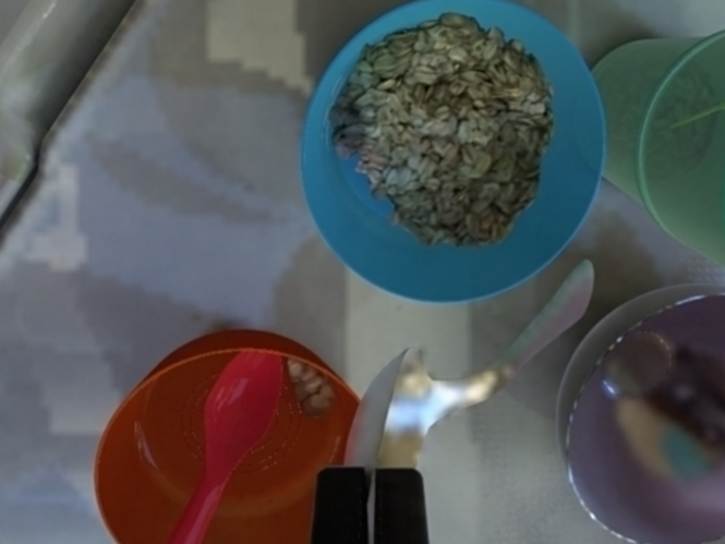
**Question:** Depth to the bowl @ x=686, y=376, please. Round it. Spell it out.
**Answer:** Forty-four centimetres.

**Question:** What is the distance between the camera and the oats @ x=522, y=75? Round it. Spell it out.
**Answer:** Thirty-six centimetres.

**Question:** What distance is the spot at pixel x=61, y=449 from the camera at? Round it. Spell it out.
**Answer:** Forty-one centimetres.

**Question:** How far off is the spot at pixel x=73, y=295 from whoever took this picture? Round it. Spell it out.
**Answer:** Thirty-eight centimetres.

**Question:** The spot at pixel x=210, y=37 or the spot at pixel x=713, y=346, farther from camera?
**Answer:** The spot at pixel x=713, y=346.

**Question:** From the camera, how far is the spot at pixel x=517, y=288? Round it. Spell it out.
**Answer:** Forty-one centimetres.

**Question:** the depth at the spot at pixel x=12, y=173? Round it. Spell it out.
**Answer:** Thirty-seven centimetres.

**Question:** In this picture, how far from the camera is the spot at pixel x=354, y=138? Round it. Spell it out.
**Answer:** Thirty-seven centimetres.

